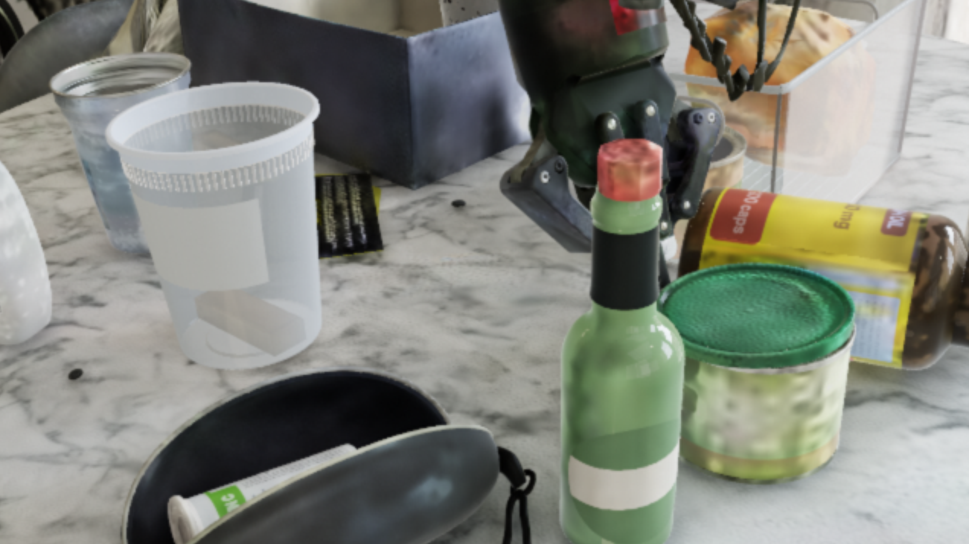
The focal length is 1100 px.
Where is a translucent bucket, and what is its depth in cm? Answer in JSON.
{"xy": [206, 214], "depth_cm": 56.9}
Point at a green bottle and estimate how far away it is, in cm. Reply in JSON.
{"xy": [620, 334], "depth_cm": 41.9}
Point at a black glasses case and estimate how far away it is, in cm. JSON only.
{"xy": [380, 502], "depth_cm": 42.5}
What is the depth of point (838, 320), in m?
0.49
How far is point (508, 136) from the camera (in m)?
0.89
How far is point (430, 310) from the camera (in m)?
0.67
